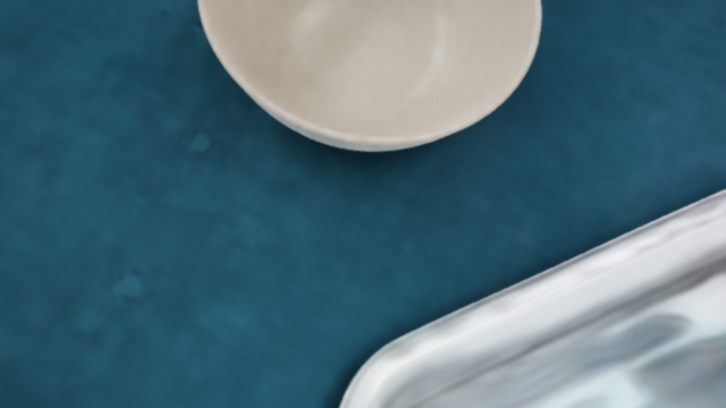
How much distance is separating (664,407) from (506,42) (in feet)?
0.466

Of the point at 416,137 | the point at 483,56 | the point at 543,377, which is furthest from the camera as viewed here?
the point at 483,56

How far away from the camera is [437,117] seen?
0.300 metres

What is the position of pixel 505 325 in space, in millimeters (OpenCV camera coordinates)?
(48, 41, 276)

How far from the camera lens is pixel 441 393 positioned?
27.8 cm

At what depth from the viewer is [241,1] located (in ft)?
0.985

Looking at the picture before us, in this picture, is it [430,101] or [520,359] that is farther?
[430,101]

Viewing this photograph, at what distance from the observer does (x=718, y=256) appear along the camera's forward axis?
0.311 m

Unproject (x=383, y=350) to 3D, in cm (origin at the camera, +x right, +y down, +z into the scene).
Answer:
(0.7, 4.8, 26.4)

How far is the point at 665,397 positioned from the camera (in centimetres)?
28.8

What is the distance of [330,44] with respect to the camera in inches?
12.66

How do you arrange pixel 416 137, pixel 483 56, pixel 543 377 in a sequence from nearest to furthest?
pixel 416 137
pixel 543 377
pixel 483 56

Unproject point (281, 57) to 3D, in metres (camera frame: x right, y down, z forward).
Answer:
(-0.031, -0.056, 0.312)

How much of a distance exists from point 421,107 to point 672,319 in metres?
0.122

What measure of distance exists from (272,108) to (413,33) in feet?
0.306

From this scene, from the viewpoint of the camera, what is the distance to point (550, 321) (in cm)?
28.6

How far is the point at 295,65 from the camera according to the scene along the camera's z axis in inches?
12.34

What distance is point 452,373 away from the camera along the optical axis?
277 mm

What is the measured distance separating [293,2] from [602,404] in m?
0.190

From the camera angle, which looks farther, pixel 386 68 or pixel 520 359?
pixel 386 68

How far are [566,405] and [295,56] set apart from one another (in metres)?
0.164

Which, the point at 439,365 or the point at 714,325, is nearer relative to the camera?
the point at 439,365

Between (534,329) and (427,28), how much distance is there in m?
0.126
